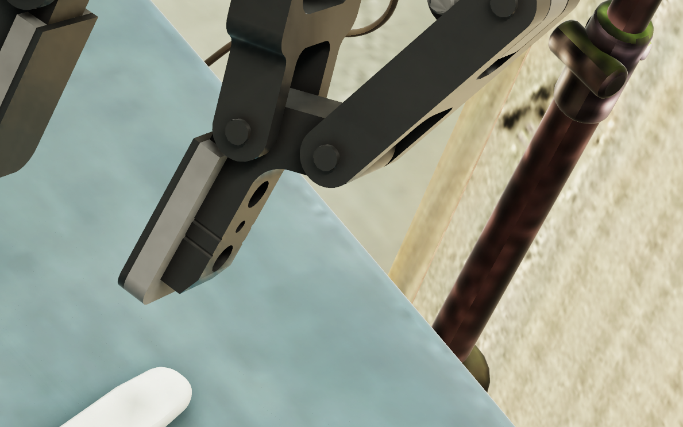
* **depth to the dark stand @ (631,27):** 1.22 meters
* **the spot at pixel (186,390) → the dark stand @ (631,27) length:** 0.56 meters
* **sensor-to-spot at pixel (186,390) distance:** 0.70 meters
* **range to the spot at pixel (590,341):** 1.64 meters
* **depth of the spot at pixel (436,180):** 1.75 meters
